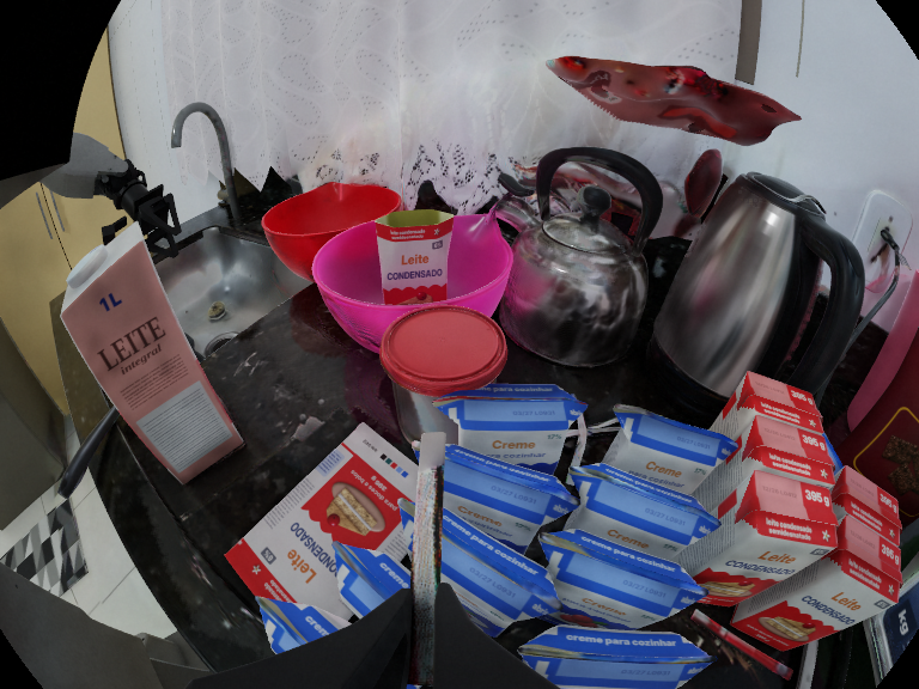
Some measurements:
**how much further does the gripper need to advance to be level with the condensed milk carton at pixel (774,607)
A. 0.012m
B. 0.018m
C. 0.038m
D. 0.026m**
C

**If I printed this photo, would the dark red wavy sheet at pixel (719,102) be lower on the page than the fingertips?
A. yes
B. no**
B

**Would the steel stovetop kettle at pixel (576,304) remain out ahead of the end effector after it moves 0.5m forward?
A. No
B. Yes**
A

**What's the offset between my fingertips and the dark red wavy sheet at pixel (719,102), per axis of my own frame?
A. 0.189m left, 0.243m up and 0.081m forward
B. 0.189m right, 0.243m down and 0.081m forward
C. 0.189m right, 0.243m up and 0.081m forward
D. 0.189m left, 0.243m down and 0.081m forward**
C

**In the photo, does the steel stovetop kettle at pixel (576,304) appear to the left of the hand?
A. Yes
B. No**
B

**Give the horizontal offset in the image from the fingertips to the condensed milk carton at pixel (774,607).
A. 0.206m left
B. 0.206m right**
B

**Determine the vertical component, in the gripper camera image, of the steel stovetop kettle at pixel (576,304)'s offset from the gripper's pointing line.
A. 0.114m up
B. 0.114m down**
A

